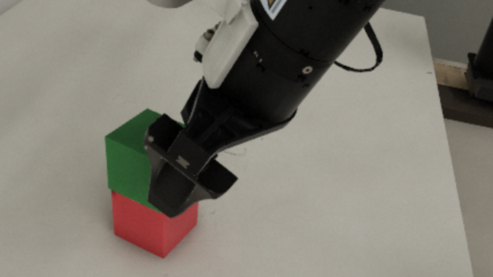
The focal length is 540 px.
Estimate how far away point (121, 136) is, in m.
0.39
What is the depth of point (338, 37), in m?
0.27
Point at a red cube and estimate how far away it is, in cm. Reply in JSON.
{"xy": [144, 235], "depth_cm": 43.4}
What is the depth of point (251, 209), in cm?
50.4
